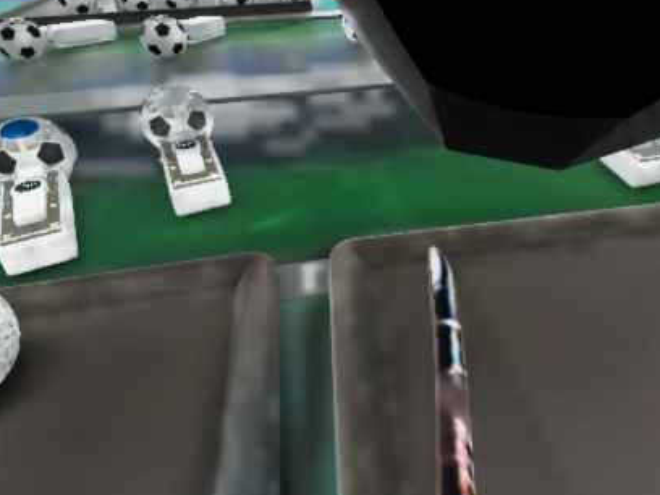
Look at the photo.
Input: How far is pixel x=76, y=5 away from pixel x=117, y=84? Report lengths in millimetres.
Output: Looks like 386 mm.
Input: Along the viewing direction, how far away is pixel x=28, y=254? Report lengths in millimetres.
Output: It's roughly 419 mm from the lens.
Input: Which sits closer to the camera, pixel x=50, y=258 or pixel x=647, y=408, in this frame?
Output: Should be pixel x=647, y=408.
Input: Tell me how far into the scene pixel x=39, y=269 sits, measured from the camera. Report lengths in millimetres.
Output: Pixel x=39, y=269 sits about 431 mm away.
Input: In this picture, how far from the camera is pixel x=76, y=5? Report lengths in millimetres.
Output: It's about 1064 mm away.
Input: Checking: how far is pixel x=604, y=338 from my camera right now? Report lengths in millimetres.
Output: Pixel x=604, y=338 sits about 282 mm away.
Input: Depth estimate for pixel x=117, y=84, please. Report lengths in millimetres.
Output: I'd say 789 mm.
